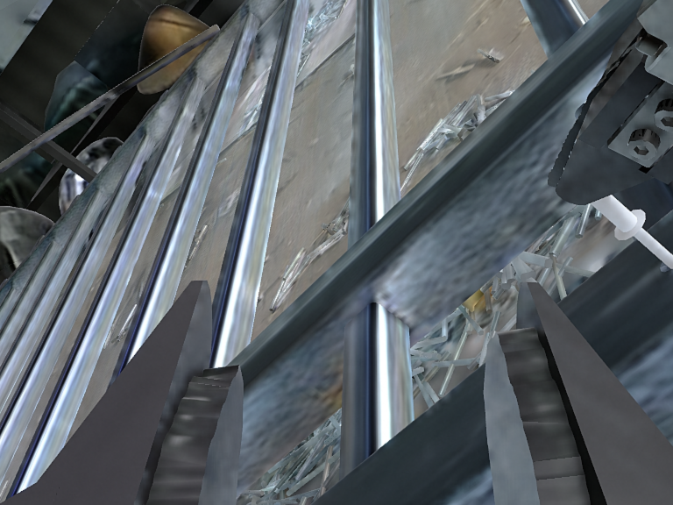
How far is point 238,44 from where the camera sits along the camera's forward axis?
48.71 inches

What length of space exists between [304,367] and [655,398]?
0.651 feet

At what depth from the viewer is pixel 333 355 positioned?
1.318 feet

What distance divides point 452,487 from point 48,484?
0.667 feet

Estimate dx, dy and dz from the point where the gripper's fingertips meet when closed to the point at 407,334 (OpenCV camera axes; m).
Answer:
(0.026, 0.029, 0.302)

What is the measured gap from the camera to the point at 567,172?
20.9 cm

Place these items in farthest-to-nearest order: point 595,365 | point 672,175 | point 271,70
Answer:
point 271,70
point 672,175
point 595,365

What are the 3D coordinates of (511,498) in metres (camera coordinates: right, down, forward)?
(0.013, 0.018, 0.070)

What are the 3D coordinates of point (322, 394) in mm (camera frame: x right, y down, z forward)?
(-6, 61, 413)

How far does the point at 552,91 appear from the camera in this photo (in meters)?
0.349

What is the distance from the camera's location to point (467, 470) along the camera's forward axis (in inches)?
9.74

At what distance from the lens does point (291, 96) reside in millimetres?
858

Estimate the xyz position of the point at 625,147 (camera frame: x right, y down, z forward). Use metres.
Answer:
(0.056, -0.020, 0.183)

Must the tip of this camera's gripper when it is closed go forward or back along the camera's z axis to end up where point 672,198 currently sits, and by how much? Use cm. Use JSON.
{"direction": "forward", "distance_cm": 17.7}

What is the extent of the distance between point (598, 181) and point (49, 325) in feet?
2.992

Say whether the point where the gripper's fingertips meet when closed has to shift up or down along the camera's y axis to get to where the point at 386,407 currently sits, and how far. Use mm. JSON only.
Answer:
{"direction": "down", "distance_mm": 51}

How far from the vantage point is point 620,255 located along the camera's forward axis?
25.1cm

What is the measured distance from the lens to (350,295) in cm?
38.7

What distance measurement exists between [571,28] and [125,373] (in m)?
0.356

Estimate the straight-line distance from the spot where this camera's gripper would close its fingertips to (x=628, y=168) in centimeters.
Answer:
12.7

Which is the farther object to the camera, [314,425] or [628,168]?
[314,425]

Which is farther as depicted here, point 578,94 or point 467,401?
point 578,94

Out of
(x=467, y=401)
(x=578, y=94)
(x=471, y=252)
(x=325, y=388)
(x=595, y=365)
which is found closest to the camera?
(x=595, y=365)

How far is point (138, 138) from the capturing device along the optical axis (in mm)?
1463

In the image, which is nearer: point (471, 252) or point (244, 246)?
point (471, 252)

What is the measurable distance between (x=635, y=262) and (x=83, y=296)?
0.926 meters
